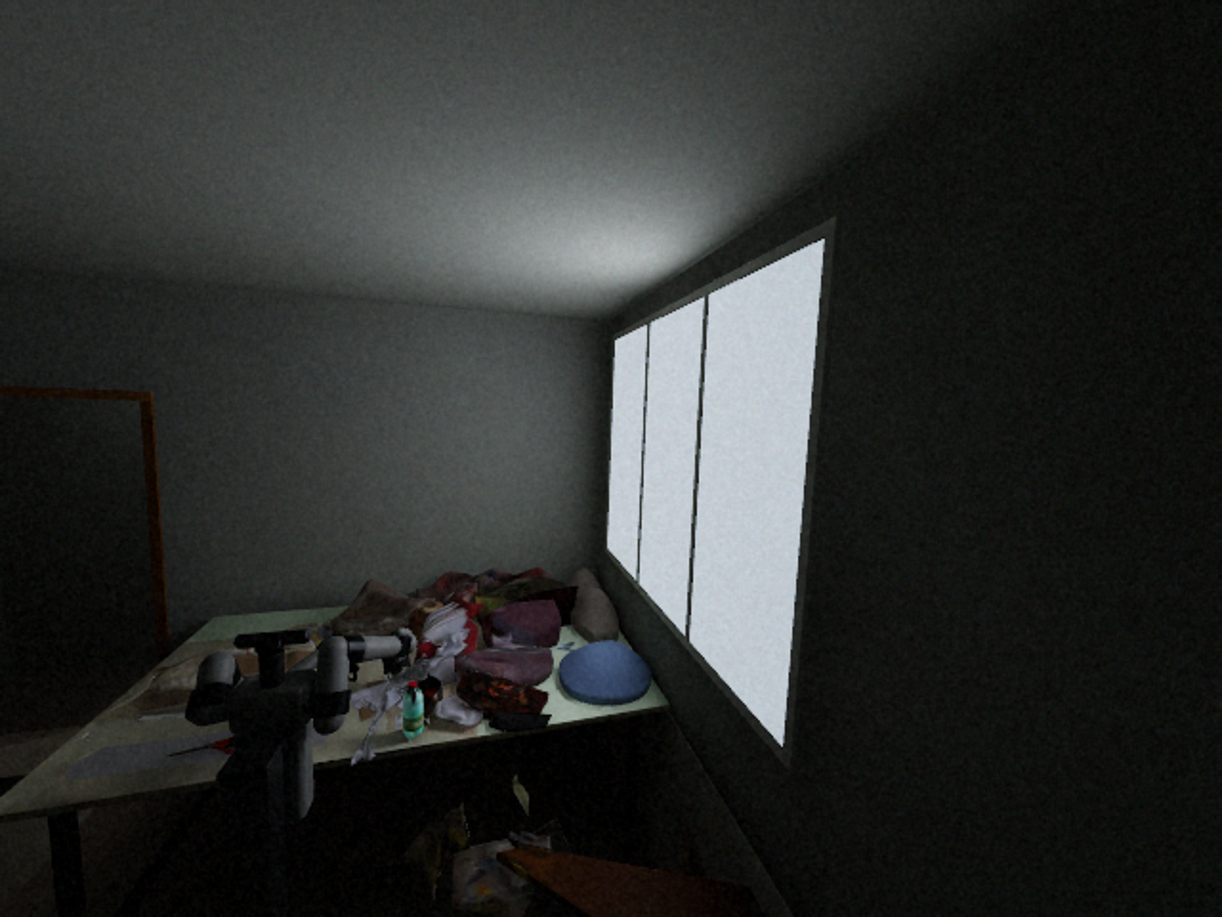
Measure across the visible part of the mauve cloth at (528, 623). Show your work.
Real size ≈ 40.5 cm
Edge pixels: (481, 623), (560, 623)
Apparent size = 560 − 481 = 79 px
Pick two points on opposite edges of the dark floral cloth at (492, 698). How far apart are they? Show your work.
Real size ≈ 37.1 cm
Edge pixels: (456, 689), (541, 710)
Apparent size = √((541 − 456)² + (710 − 689)²) = 88 px
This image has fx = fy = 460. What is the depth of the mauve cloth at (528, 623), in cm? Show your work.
Depth = focal length × real size ÷ apparent size = 460 × 40.5 ÷ 79 = 235.8 cm
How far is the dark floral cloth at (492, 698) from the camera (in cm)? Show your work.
Depth = focal length × real size ÷ apparent size = 460 × 37.1 ÷ 88 = 193.9 cm
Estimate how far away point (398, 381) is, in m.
2.735
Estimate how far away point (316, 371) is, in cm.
261.6
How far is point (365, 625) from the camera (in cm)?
230.9
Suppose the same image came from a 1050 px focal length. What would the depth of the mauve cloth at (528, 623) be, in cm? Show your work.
Depth = focal length × real size ÷ apparent size = 1050 × 40.5 ÷ 79 = 538.3 cm
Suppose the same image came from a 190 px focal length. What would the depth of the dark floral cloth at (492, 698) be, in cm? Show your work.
Depth = focal length × real size ÷ apparent size = 190 × 37.1 ÷ 88 = 80.1 cm
